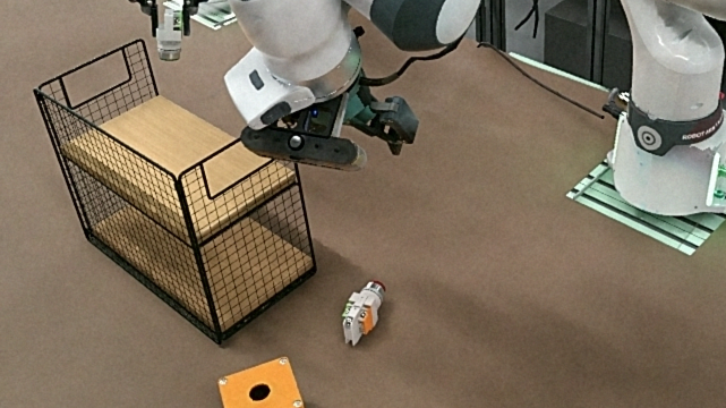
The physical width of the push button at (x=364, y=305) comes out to 4.3 centimeters.
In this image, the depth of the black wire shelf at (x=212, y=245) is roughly 119.0 centimeters.
